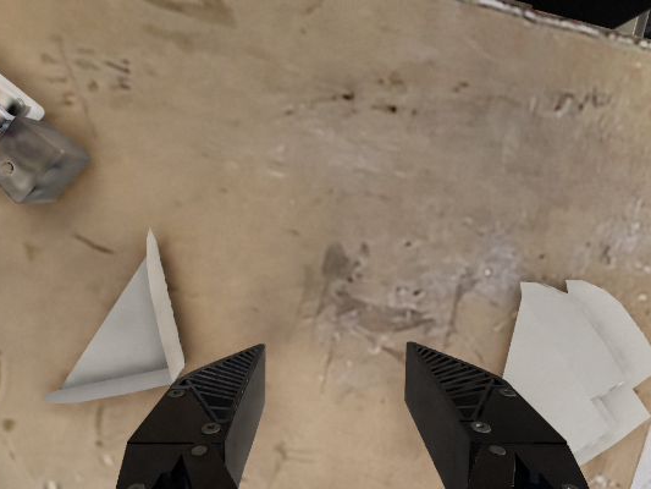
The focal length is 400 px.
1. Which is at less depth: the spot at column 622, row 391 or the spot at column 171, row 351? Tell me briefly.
the spot at column 171, row 351
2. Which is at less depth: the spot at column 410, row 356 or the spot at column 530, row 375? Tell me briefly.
the spot at column 410, row 356
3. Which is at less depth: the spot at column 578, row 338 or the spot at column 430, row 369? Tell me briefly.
the spot at column 430, row 369
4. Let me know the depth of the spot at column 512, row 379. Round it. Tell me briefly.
Roughly 8 in.
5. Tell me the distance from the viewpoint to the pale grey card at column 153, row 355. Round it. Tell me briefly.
8 in, roughly.
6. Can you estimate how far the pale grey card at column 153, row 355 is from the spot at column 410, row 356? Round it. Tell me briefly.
About 5 in, straight-line.
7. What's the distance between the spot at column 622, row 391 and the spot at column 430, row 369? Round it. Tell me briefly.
5 in or so.
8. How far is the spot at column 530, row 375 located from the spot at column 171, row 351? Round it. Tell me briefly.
Close to 7 in.
